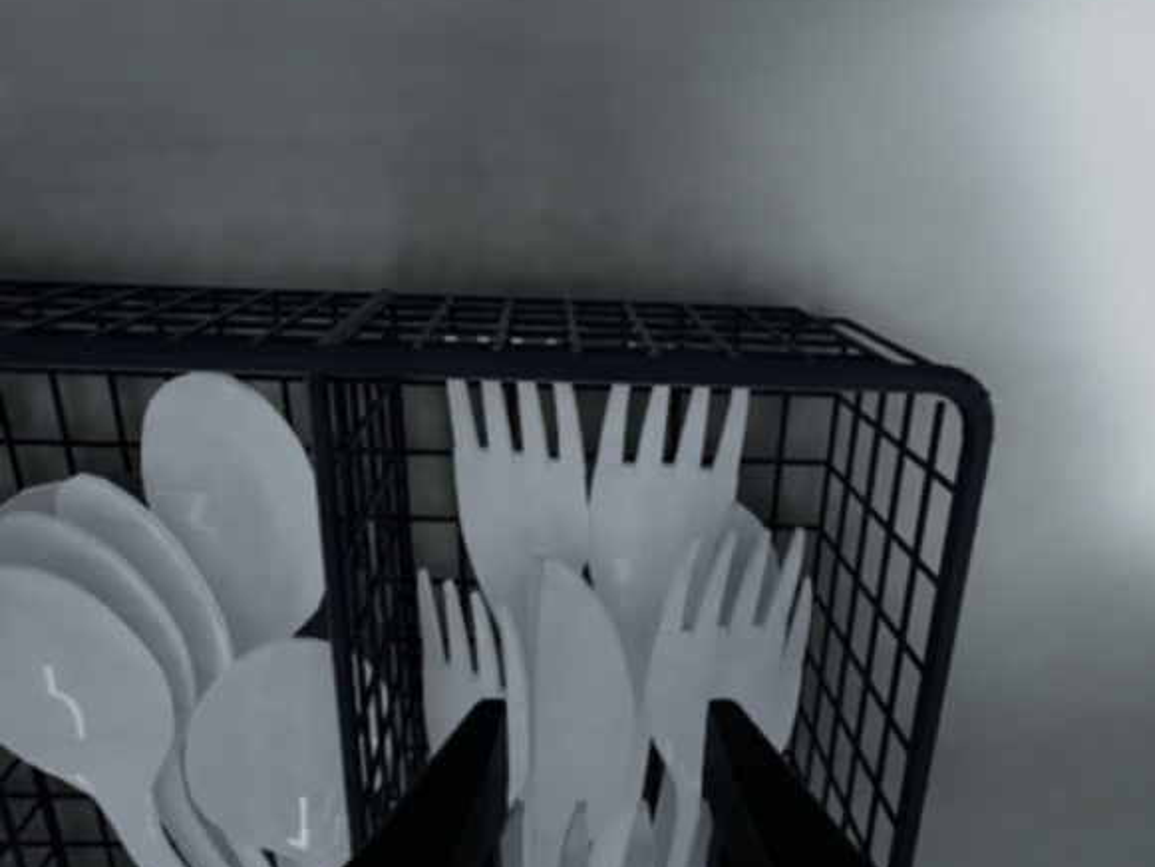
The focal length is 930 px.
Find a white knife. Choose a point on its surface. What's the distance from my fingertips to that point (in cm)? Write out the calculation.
Where the fingertips would meet: pixel (606, 742), depth ≈ 10.6 cm
White knife: pixel (575, 667), depth ≈ 17.4 cm
Forward = object depth - fingertip depth = 17.4 - 10.6 = 6.8 cm
Right of the fingertips ≈ -0.8 cm
Down from the fingertips ≈ 1.2 cm
Total distance = √(forward² + right² + down²) = √(6.8² + (-0.8)² + 1.2²) = 7.0 cm
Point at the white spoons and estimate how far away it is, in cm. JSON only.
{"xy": [72, 722], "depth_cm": 17.0}
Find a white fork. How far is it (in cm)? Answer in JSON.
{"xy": [748, 671], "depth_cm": 18.4}
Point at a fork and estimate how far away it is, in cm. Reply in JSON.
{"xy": [448, 681], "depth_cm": 19.1}
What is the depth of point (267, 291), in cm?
16.0
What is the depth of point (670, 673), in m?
0.179
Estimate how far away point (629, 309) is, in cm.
15.8
